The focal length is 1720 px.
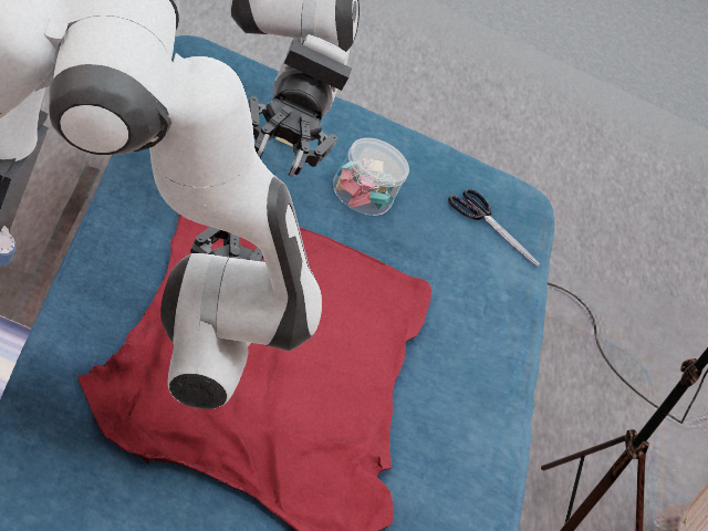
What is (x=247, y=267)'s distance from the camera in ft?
6.538

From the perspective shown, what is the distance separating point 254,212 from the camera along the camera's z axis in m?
1.839

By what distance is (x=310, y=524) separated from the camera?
7.175ft

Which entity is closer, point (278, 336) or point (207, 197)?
point (207, 197)

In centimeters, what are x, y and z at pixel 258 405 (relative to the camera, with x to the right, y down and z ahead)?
(-12.8, 18.7, 230.0)

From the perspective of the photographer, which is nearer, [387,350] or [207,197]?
[207,197]

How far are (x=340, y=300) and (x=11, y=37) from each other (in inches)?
36.96

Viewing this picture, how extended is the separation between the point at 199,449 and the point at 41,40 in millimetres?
696

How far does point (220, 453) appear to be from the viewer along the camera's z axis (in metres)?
2.211

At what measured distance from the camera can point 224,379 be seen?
6.580 ft

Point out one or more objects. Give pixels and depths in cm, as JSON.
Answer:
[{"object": "scissors", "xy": [478, 208], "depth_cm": 280.4}]

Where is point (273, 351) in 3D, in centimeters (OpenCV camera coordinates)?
(-11.1, 11.9, 237.7)

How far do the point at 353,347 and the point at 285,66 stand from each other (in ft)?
1.350

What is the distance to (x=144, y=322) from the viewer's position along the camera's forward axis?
2327 millimetres

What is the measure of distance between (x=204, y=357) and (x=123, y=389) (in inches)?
10.12

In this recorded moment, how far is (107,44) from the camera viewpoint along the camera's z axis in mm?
1661

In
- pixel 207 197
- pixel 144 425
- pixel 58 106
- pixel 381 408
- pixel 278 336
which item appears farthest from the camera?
pixel 381 408

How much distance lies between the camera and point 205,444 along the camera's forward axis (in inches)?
86.72
